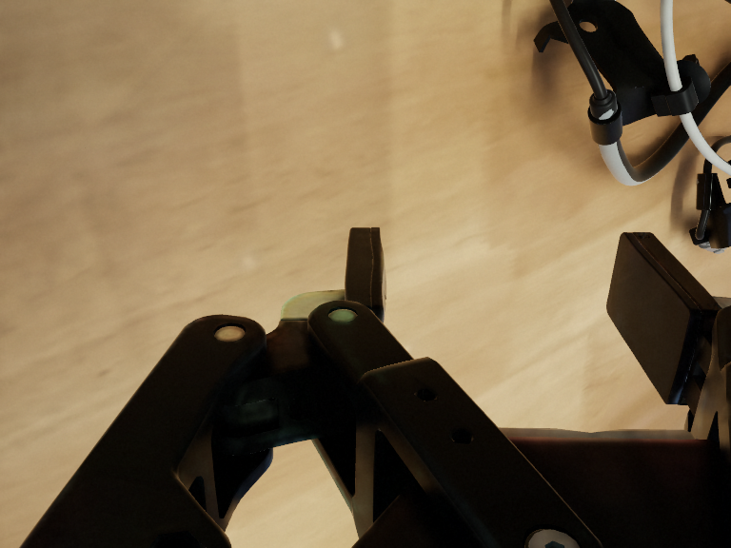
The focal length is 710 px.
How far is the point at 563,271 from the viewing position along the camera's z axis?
0.335 meters

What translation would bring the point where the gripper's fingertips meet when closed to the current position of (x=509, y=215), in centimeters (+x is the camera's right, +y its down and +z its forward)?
(2.9, -2.2, 12.6)

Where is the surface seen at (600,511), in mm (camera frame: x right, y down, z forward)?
(28, 28, 85)

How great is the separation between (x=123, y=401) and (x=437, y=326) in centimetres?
13.1

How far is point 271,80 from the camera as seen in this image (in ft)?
0.680

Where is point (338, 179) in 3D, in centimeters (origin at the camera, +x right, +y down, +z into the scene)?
(-0.9, -3.2, 23.6)

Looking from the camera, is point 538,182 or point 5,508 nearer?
point 5,508

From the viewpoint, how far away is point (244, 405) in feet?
0.380

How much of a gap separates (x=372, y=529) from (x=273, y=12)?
0.158m

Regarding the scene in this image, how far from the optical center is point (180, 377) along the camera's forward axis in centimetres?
10.3

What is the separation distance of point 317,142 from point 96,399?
10.5 cm

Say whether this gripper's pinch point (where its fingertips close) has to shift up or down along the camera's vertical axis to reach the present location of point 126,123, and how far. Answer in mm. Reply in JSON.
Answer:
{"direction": "up", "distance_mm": 37}

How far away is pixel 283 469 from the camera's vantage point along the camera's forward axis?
276 mm

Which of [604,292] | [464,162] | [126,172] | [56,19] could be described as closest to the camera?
[56,19]

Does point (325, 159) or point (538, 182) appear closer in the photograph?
point (325, 159)

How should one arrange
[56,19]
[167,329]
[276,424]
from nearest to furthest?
[276,424] → [56,19] → [167,329]

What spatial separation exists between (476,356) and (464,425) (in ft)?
0.775

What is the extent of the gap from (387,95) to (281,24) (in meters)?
0.047

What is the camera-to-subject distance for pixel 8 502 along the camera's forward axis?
0.211m

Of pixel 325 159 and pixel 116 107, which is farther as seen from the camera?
pixel 325 159

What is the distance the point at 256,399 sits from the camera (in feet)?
0.374

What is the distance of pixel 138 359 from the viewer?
218mm

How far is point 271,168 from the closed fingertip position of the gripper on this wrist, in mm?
83

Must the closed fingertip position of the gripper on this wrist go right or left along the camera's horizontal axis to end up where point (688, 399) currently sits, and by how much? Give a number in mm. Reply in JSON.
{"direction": "right", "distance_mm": 30}

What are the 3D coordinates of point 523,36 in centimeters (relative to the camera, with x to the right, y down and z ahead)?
(5.8, -8.7, 25.9)

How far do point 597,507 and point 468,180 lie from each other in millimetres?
198

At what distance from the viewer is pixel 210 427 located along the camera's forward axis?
99 millimetres
